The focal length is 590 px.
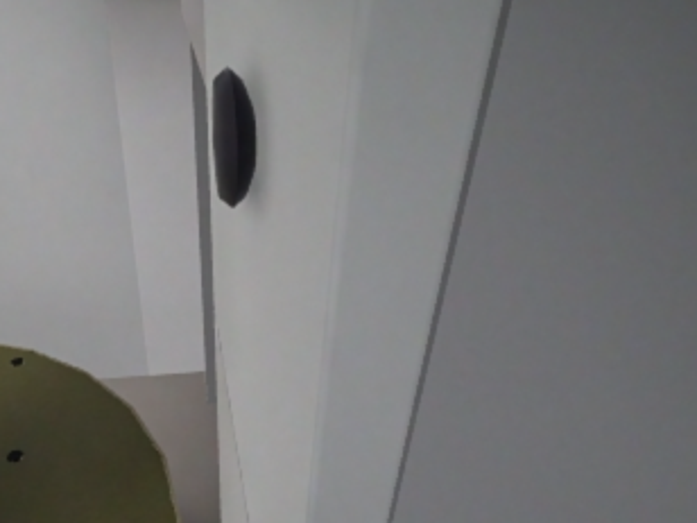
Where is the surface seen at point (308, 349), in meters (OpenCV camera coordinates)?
(-0.007, 0.014, 0.090)

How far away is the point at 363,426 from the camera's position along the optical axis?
0.089m

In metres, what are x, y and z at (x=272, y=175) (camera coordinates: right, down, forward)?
(-0.016, -0.016, 0.114)

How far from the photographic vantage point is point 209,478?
33.72 inches

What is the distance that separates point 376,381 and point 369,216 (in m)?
0.026

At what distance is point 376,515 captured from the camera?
10.1 centimetres

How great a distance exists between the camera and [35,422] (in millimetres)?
455

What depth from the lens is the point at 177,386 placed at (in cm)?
104.2

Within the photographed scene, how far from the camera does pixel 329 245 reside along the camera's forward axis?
0.076 metres

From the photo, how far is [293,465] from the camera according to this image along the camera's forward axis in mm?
107

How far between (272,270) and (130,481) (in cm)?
37.1

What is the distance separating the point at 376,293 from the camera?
7.8 centimetres

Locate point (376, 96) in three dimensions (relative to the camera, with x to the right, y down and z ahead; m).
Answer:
(0.002, -0.017, 0.066)

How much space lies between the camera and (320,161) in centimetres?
7.8
